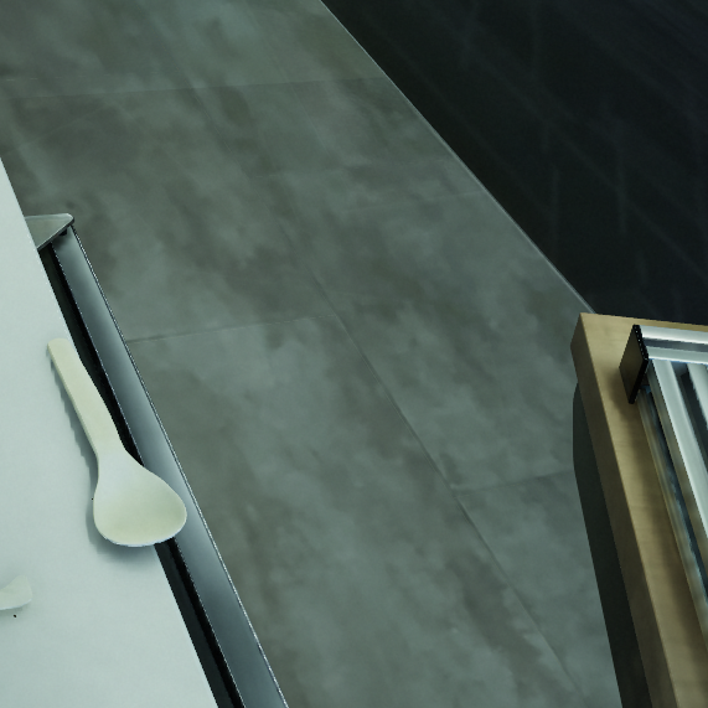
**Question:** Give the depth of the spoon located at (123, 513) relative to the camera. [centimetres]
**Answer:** 51

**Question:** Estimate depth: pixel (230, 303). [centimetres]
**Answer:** 210

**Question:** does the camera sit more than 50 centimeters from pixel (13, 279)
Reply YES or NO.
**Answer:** YES

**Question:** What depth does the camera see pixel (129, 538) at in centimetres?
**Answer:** 50

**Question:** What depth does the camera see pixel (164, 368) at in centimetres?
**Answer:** 194

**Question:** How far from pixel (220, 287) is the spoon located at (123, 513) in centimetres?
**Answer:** 164

